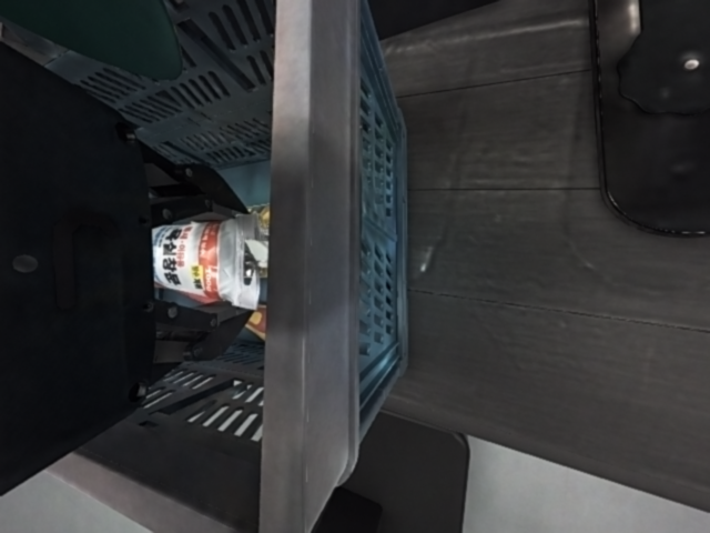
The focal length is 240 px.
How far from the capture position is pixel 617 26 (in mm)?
155

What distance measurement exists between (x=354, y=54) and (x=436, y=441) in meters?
0.845

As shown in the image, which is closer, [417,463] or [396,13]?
[396,13]

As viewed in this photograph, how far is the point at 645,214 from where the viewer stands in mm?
143

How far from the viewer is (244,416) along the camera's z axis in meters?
0.105

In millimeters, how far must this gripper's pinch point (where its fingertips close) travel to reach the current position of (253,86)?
217

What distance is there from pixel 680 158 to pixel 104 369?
0.274 m

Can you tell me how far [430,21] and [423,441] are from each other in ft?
2.815

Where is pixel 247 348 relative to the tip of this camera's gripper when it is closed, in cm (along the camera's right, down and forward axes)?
(-1.7, 7.6, 6.0)

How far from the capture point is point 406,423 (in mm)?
705

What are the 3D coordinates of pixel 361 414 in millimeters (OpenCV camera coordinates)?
(3, 62, 102)

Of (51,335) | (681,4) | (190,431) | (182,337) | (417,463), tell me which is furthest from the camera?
(417,463)

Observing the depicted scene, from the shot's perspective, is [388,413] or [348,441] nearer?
[348,441]

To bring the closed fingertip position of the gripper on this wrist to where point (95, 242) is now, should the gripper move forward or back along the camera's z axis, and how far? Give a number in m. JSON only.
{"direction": "back", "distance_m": 0.102}

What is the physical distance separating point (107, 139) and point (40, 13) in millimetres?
42

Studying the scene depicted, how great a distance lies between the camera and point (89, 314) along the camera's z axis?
0.056m

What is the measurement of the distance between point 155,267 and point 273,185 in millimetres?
142

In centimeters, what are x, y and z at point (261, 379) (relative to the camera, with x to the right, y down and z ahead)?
(-5.7, 6.8, 14.7)

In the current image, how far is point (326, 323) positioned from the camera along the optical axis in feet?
0.203

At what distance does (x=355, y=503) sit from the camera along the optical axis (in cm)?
70.9

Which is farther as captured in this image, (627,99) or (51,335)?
(627,99)

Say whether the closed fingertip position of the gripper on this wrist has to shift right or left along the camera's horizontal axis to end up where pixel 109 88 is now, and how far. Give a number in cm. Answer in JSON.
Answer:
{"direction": "left", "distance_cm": 8.3}

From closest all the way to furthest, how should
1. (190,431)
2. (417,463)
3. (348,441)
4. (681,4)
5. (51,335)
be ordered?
1. (51,335)
2. (348,441)
3. (190,431)
4. (681,4)
5. (417,463)

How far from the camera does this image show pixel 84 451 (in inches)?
3.01

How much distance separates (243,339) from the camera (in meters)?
0.238

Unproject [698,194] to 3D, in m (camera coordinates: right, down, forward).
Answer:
(0.192, -0.040, 0.136)
